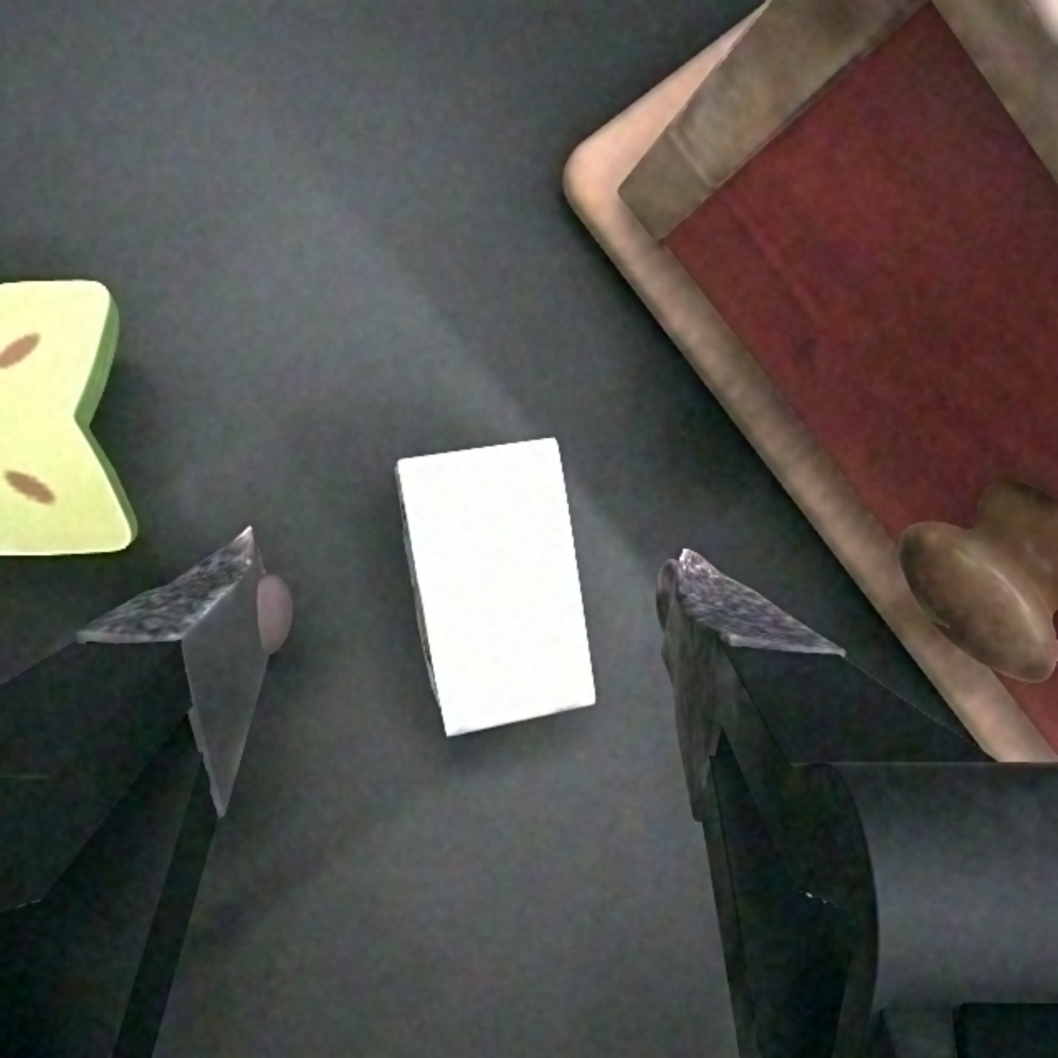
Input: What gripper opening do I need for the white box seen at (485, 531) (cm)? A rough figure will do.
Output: Close to 2cm.
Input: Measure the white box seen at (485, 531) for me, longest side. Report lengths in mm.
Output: 36mm.
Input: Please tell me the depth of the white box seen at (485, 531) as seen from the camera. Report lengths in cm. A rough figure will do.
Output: Somewhere near 14cm.
